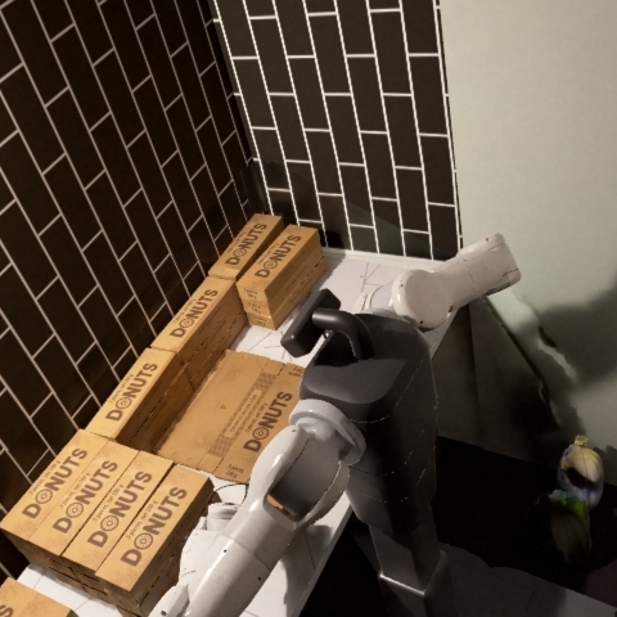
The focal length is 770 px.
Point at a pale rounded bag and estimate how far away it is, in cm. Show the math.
Pixel: (582, 478)
Edge pixels: (561, 456), (602, 484)
Apparent size = √((602 − 561)² + (484 − 456)²) = 50 px
Actual size ≈ 14.0 cm
Distance from the camera = focal length × actual size / apparent size = 770 × 14.0 / 50 = 215.6 cm
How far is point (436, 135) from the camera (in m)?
1.857
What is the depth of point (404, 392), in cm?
120.1
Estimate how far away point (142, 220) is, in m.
1.885
